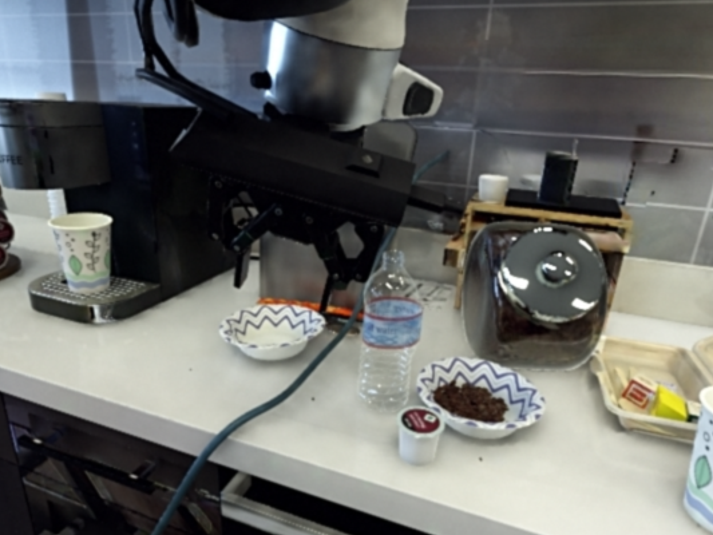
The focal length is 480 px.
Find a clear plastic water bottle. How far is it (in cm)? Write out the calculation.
Position in the image: (388, 314)
Edge pixels: (385, 410), (397, 250)
Span in the image = sqrt((397 - 385)**2 + (410 - 250)**2) = 160 px
Physical span ~ 18.8 cm
Distance = focal length * physical span / span in the image = 480 * 18.8 / 160 = 56.4 cm
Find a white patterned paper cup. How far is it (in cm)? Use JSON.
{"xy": [68, 232], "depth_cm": 71.8}
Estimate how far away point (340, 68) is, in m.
0.28
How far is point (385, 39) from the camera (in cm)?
27.6
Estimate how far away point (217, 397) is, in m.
0.58
